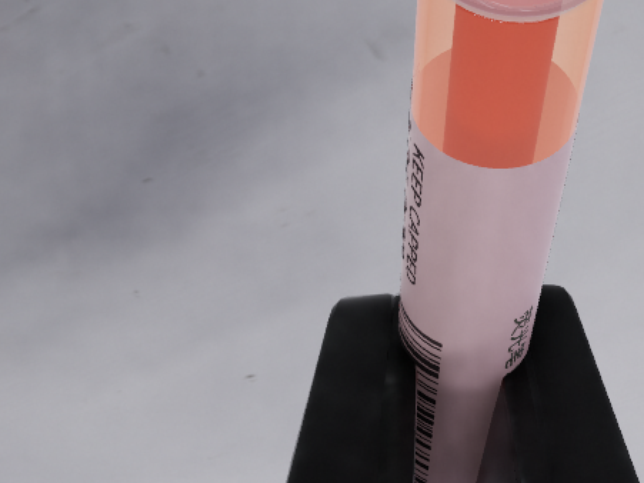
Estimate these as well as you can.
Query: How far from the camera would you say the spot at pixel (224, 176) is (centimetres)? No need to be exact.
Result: 28 centimetres
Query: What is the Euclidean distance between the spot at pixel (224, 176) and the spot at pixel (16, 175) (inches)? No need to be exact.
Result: 2 inches
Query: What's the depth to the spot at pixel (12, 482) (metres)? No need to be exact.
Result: 0.39 metres
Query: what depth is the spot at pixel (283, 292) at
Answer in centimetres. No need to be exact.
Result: 31 centimetres
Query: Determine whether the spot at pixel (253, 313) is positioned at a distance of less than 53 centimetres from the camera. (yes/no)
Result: Yes
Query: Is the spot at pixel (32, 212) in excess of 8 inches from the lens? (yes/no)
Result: Yes
